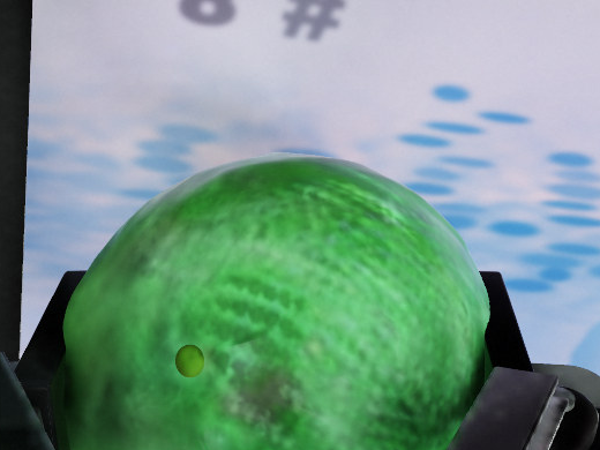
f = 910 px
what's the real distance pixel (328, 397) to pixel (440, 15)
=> 110 mm
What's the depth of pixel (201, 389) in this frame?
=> 134 mm
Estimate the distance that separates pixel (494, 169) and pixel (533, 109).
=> 19 mm
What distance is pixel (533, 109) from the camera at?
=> 224 mm
